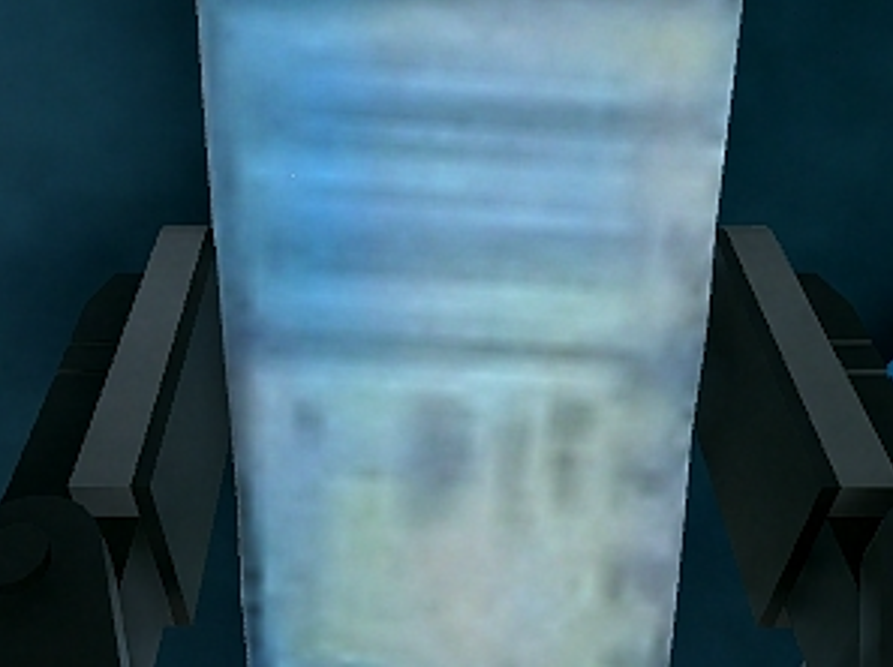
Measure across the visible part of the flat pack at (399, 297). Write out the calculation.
True size: about 5.3 cm
Edge pixels: (220, 297), (708, 297)
Size in the image = 708 - 220 = 488 px
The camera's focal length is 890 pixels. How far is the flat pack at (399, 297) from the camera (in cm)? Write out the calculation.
Depth = focal length * true size / size in the image = 890 * 5.3 / 488 = 9.7 cm
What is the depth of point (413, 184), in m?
0.094
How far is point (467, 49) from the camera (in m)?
0.089
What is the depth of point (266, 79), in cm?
9.0
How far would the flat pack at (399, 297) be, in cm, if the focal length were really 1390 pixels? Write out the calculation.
Depth = focal length * true size / size in the image = 1390 * 5.3 / 488 = 15.1 cm
